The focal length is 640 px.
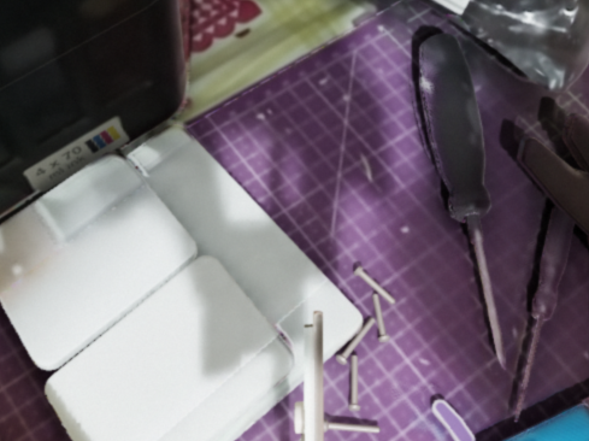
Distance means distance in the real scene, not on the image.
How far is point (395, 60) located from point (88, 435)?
213 millimetres

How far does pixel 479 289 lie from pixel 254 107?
125 mm

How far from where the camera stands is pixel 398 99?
0.301 m

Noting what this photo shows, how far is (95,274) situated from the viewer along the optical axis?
236mm

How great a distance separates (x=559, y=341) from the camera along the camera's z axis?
0.833 feet

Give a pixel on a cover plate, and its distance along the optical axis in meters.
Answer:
(166, 406), 0.217 meters

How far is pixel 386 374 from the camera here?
241mm

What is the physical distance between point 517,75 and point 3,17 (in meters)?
0.227

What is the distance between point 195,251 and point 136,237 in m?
0.023

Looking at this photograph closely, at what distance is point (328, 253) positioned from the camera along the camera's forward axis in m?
0.262

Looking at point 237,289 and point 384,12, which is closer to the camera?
point 237,289

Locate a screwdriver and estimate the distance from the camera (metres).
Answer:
[453, 124], 0.271 metres

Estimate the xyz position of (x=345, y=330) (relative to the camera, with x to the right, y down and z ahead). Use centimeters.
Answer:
(1.9, 4.2, 24.3)

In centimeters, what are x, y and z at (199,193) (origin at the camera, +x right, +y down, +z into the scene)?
(-3.9, -1.0, 26.4)

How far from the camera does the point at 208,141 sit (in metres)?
0.281

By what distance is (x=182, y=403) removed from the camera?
218 millimetres

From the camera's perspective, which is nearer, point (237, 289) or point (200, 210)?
point (237, 289)

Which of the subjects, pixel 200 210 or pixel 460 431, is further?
pixel 200 210

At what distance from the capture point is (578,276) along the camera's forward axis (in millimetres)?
268
